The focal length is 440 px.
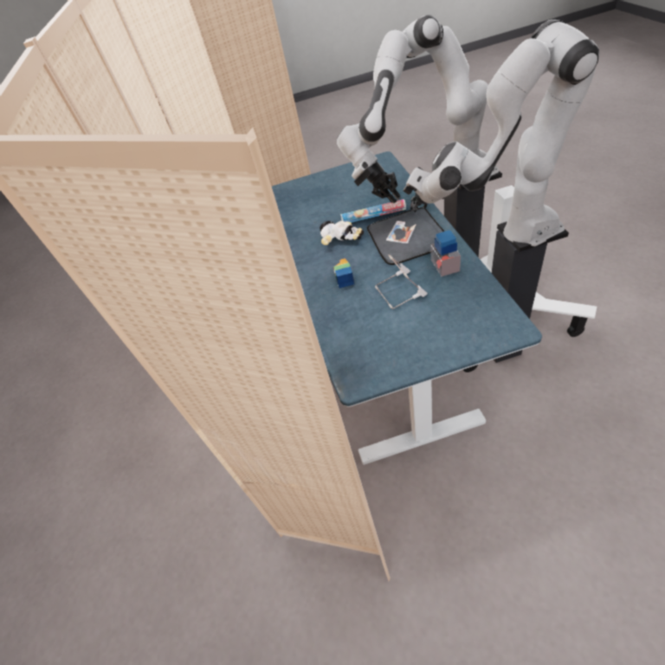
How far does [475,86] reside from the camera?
5.989ft

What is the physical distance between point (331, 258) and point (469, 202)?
2.544 feet

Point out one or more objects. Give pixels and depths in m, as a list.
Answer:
- clear plastic box (449, 263): 1.659 m
- dark grey mat (429, 232): 1.870 m
- plastic food wrap roll (372, 214): 1.991 m

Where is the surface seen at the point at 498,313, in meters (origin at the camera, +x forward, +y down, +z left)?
(1.533, -0.067, -0.571)

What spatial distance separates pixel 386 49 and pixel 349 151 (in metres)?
0.381

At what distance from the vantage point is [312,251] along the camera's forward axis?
6.356 feet

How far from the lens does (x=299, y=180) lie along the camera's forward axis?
2.358m

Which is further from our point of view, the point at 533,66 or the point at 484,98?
the point at 484,98

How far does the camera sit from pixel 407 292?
1.675 meters

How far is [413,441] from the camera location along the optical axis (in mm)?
2028

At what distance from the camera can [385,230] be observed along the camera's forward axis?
1.936 m

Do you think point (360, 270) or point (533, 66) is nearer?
point (533, 66)

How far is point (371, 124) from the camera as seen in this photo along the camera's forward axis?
1.651m

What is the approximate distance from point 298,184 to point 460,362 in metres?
1.392

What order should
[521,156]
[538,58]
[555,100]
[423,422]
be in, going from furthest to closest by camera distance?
1. [423,422]
2. [521,156]
3. [555,100]
4. [538,58]

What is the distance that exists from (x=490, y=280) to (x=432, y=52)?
93.8 centimetres

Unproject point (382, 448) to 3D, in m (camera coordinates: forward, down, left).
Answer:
(2.029, 0.531, -0.227)

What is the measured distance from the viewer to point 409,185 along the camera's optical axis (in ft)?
4.954
